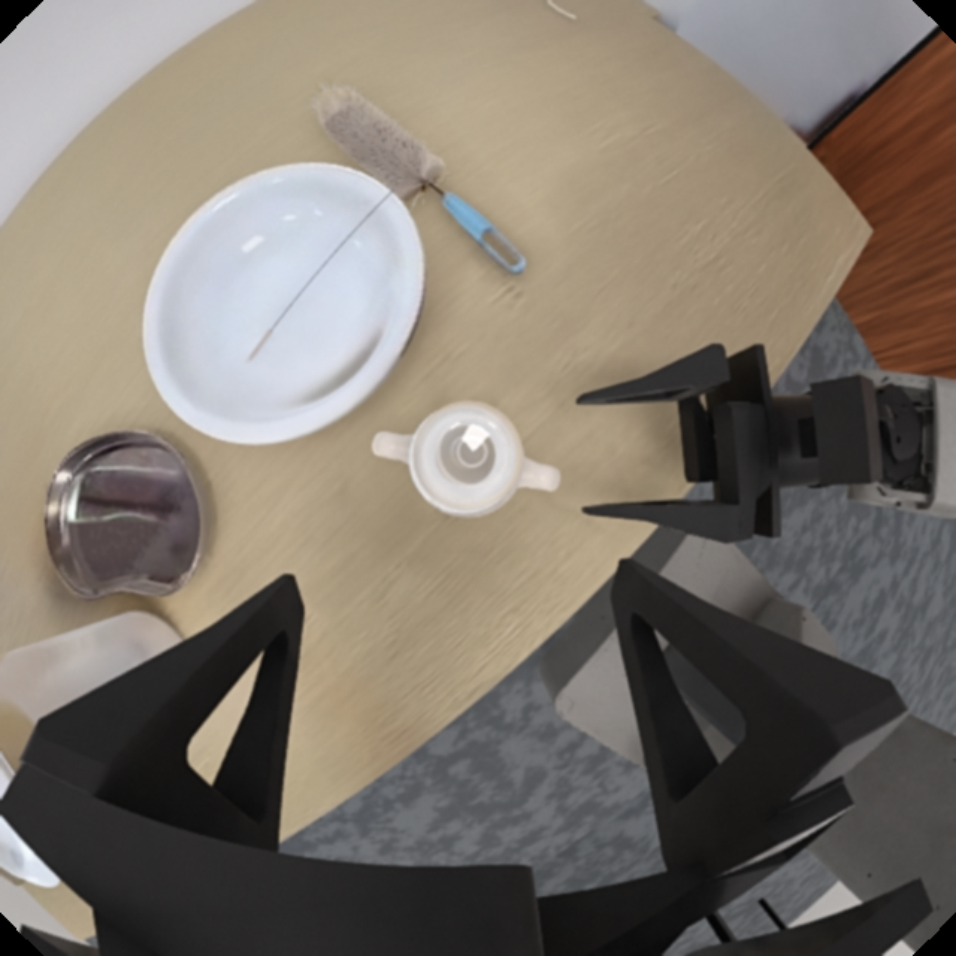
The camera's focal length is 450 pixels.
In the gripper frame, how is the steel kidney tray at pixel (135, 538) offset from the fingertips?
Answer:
Left 0.263 m, down 0.104 m and forward 0.155 m
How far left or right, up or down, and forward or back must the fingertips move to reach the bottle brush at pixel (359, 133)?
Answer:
Left 0.070 m, up 0.181 m and forward 0.289 m
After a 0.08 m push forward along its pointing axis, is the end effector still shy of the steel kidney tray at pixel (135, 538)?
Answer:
Yes
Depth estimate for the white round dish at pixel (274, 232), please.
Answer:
Around 0.278 m
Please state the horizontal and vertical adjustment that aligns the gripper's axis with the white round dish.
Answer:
Left 0.134 m and up 0.104 m
